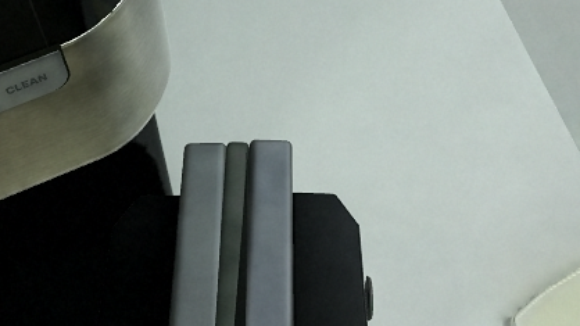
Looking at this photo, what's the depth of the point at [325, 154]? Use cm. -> Maybe 45.7 cm.
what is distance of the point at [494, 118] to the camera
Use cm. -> Roughly 46.9 cm from the viewpoint.
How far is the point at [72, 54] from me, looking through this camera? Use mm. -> I'd say 160 mm.
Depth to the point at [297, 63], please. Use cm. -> Approximately 48.5 cm.
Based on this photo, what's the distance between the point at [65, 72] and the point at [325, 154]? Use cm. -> Approximately 30.2 cm.
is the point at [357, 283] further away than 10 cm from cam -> no
